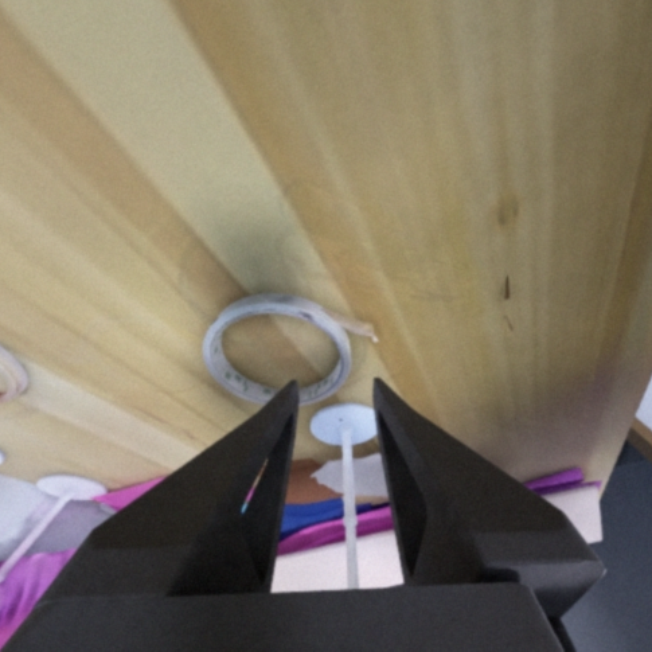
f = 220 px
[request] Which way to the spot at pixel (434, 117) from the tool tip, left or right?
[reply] Right.
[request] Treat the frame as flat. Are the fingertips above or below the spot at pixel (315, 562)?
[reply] Above.
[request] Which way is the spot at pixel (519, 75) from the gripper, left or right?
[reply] Right.
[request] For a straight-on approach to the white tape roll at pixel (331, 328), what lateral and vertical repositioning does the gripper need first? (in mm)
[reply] Left: 2 mm / up: 21 mm.
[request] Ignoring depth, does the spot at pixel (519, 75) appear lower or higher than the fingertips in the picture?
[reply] Higher.
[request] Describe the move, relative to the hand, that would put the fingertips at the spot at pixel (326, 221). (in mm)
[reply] Left: 4 mm / up: 78 mm / forward: 26 mm.
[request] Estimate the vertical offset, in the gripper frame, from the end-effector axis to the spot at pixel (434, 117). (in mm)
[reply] Up: 116 mm.
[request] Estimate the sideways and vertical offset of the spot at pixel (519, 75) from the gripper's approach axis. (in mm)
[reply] Right: 69 mm / up: 128 mm.
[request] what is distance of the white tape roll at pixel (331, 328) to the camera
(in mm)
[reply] ~126 mm.
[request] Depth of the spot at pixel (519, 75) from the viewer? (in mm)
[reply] ~81 mm.
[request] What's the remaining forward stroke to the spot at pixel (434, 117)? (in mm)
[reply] ~20 mm.
